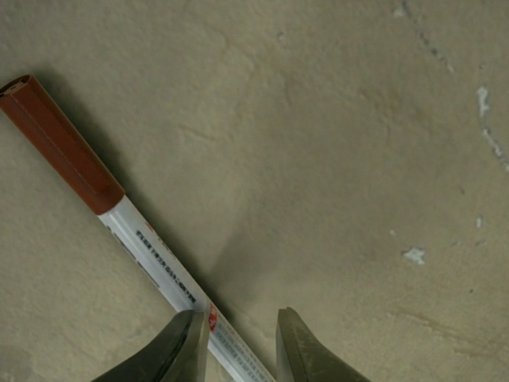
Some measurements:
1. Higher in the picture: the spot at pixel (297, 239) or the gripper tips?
the spot at pixel (297, 239)
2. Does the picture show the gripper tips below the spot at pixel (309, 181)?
yes
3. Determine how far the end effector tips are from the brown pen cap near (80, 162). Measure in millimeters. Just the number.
59
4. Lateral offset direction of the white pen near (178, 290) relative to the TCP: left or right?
left
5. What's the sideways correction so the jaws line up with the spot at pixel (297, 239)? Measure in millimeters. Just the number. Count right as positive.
+19
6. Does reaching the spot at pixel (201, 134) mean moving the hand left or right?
left
